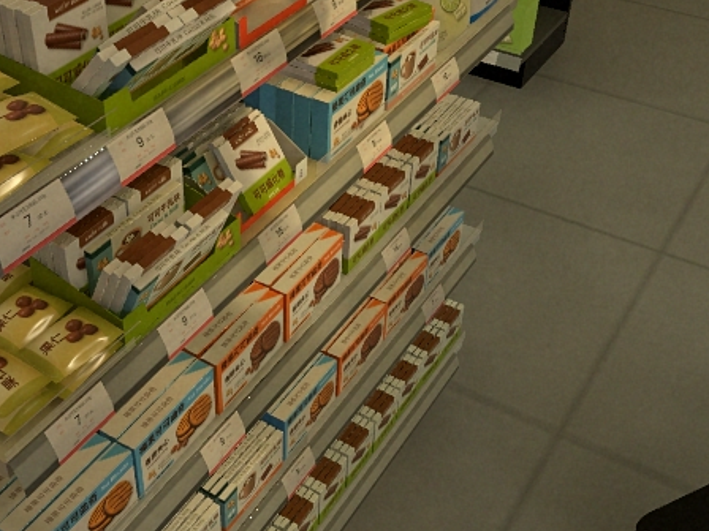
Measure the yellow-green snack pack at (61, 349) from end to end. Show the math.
True size ≈ 9.0 cm
Endpoints: (35, 369), (102, 319)
Size in pixels = √((102 - 35)² + (369 - 319)²) = 84 px
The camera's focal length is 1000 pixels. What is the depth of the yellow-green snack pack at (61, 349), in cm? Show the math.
Depth = focal length × true size / size in pixels = 1000 × 9.0 / 84 = 107.1 cm
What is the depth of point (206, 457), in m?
1.33
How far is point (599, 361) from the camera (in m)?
2.50
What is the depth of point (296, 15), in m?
1.14
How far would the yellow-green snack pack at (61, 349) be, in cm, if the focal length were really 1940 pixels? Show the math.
Depth = focal length × true size / size in pixels = 1940 × 9.0 / 84 = 207.9 cm
